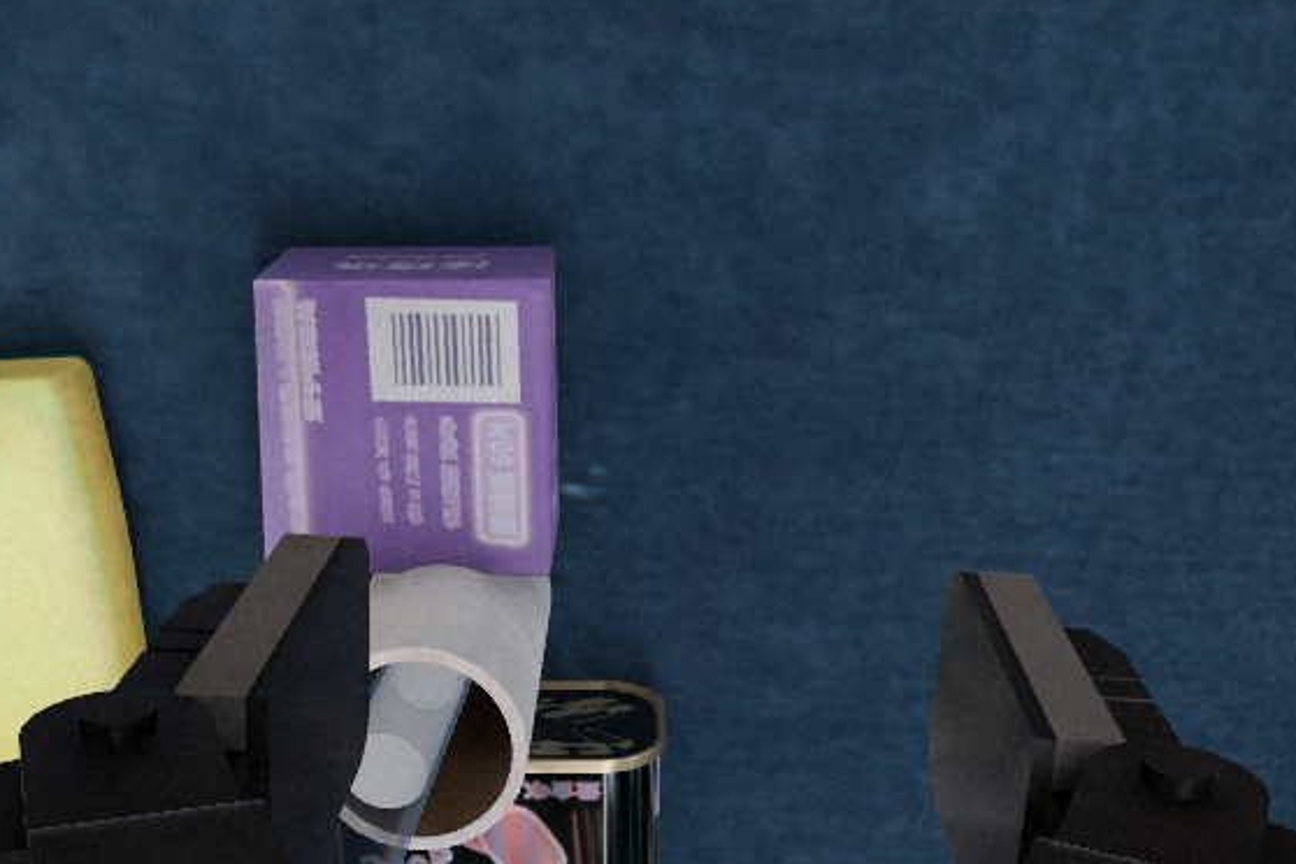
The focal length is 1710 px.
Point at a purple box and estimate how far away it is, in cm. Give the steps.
Position in the image: (437, 433)
Endpoints: (406, 246), (406, 571)
Apparent size = 571 − 246 = 325 px
True size ≈ 7.7 cm
Depth = focal length × true size ÷ apparent size = 1710 × 7.7 ÷ 325 = 40.5 cm
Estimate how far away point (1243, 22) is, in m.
0.41
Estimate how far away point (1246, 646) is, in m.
0.47
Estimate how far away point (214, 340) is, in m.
0.42
